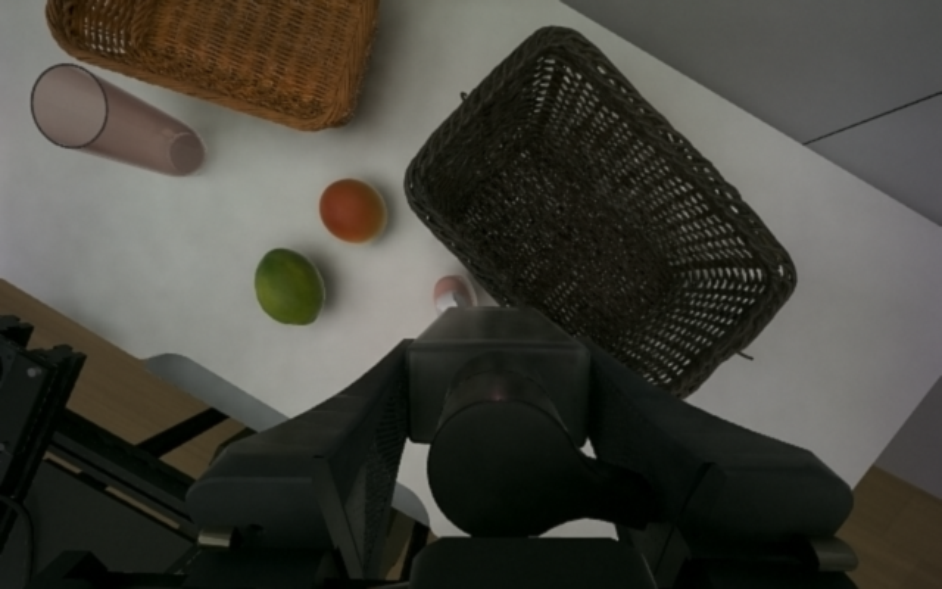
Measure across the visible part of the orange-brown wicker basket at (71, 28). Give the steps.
Actual size: about 25.6 cm
Edges: (93, 66), (369, 66)
Size in the image = 369 - 93 = 276 px
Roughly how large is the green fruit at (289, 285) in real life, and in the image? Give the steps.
Actual size: about 7.7 cm
Edges: (289, 249), (289, 323)
Size in the image = 323 - 249 = 74 px
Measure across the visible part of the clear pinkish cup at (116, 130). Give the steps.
Actual size: about 6.5 cm
Edges: (101, 158), (135, 96)
Size in the image = sqrt((135 - 101)^2 + (158 - 96)^2) = 71 px
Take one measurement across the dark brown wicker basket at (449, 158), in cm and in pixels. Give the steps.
Actual size: about 30.5 cm
Edges: (466, 92), (728, 359)
Size in the image = sqrt((728 - 466)^2 + (359 - 92)^2) = 374 px
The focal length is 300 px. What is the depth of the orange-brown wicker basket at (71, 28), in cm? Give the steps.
Distance = focal length * actual size / size in the image = 300 * 25.6 / 276 = 27.8 cm
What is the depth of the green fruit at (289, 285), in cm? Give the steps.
Distance = focal length * actual size / size in the image = 300 * 7.7 / 74 = 31.2 cm
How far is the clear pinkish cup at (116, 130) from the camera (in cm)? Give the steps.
Distance = focal length * actual size / size in the image = 300 * 6.5 / 71 = 27.5 cm
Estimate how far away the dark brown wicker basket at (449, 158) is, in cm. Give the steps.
Distance = focal length * actual size / size in the image = 300 * 30.5 / 374 = 24.5 cm
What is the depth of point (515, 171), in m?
0.32
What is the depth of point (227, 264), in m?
0.36
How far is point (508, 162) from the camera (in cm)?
32.0
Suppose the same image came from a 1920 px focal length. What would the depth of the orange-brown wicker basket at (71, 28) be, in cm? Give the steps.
Distance = focal length * actual size / size in the image = 1920 * 25.6 / 276 = 178.1 cm
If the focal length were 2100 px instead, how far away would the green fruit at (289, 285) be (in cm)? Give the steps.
Distance = focal length * actual size / size in the image = 2100 * 7.7 / 74 = 218.5 cm
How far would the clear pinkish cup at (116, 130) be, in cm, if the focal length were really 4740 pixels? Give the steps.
Distance = focal length * actual size / size in the image = 4740 * 6.5 / 71 = 433.9 cm
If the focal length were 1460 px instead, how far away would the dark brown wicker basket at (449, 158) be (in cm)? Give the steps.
Distance = focal length * actual size / size in the image = 1460 * 30.5 / 374 = 119.1 cm
